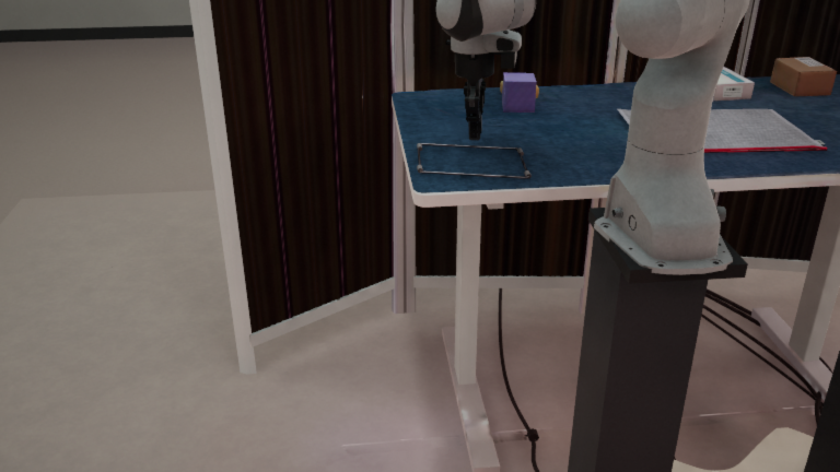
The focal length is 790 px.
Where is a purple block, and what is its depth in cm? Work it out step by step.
Location: (517, 98)
Opposite edges: (518, 73), (518, 112)
Size in the image = 112 - 73 = 39 px
Real size ≈ 9.1 cm
Distance from the camera = focal length × real size / size in the image = 790 × 9.1 / 39 = 184.3 cm
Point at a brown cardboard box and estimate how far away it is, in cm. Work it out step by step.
Location: (817, 77)
Opposite edges: (771, 76), (835, 76)
Size in the image = 835 - 771 = 64 px
Real size ≈ 14.8 cm
Distance from the camera = focal length × real size / size in the image = 790 × 14.8 / 64 = 182.7 cm
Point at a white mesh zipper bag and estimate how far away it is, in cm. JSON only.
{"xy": [738, 124], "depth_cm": 167.7}
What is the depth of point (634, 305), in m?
1.214
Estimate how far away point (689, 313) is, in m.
1.230
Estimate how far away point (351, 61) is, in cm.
192.7
